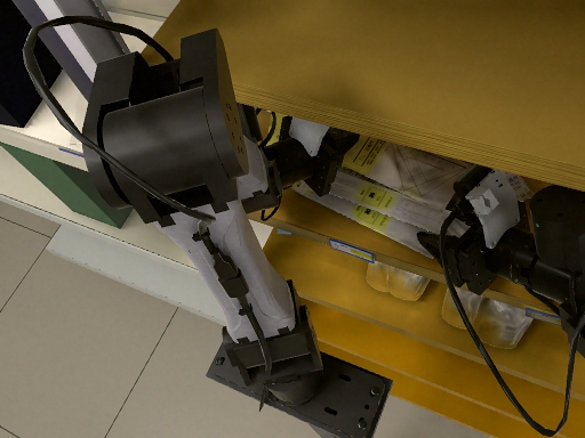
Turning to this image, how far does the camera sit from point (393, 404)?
1530 mm

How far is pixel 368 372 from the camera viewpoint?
2.106ft

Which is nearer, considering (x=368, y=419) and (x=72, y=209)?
(x=368, y=419)

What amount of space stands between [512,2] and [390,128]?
6.98 inches

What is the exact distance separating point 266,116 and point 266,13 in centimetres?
29.6

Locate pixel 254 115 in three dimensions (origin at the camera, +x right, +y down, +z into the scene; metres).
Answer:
(-0.045, -0.123, 0.663)

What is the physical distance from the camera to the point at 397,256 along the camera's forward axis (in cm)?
71.1

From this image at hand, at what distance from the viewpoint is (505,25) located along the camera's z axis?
20.24 inches

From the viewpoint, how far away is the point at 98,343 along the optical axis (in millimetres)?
1791

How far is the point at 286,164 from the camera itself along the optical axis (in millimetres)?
685

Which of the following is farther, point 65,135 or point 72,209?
point 72,209

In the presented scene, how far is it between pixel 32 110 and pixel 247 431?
1.051m

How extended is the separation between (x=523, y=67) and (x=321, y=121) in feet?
0.600

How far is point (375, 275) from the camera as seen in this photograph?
966 mm

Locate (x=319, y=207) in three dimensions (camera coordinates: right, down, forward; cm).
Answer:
(3.7, -1.7, 77.1)

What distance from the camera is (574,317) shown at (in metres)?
0.509

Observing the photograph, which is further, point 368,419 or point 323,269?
point 323,269
